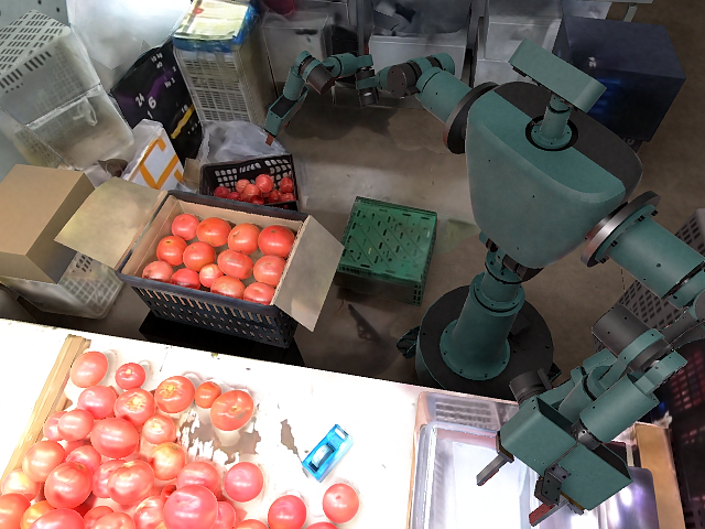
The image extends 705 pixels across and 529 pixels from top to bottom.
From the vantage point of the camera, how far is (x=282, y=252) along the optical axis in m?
1.366

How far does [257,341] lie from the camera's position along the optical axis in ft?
4.695

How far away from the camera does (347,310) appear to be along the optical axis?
2135 mm

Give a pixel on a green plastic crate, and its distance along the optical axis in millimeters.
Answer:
(392, 239), 2108 millimeters

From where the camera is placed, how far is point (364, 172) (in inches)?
102.55

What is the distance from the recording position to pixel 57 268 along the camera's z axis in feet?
6.047

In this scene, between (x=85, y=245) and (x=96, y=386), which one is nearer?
(x=96, y=386)

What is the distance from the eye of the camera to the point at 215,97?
2.545m

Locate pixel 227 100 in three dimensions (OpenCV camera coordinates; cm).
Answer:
(-67.9, -88.9, 254.9)

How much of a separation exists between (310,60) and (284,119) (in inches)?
7.31

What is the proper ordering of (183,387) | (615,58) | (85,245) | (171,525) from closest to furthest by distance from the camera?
(171,525)
(183,387)
(85,245)
(615,58)

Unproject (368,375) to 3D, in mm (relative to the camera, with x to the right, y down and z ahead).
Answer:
(67, 463, 1961)

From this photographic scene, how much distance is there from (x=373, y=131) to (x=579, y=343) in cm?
160.9

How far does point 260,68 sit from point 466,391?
2.004 meters

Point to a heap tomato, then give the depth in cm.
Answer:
(66, 487), 89.4 cm

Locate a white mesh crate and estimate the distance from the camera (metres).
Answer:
[228, 73], 2.401 metres

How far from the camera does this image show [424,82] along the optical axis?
1.063 metres

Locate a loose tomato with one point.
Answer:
[340,508]

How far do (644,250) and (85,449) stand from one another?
3.817ft

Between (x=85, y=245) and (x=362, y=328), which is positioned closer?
(x=85, y=245)

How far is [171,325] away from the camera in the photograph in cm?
147.5
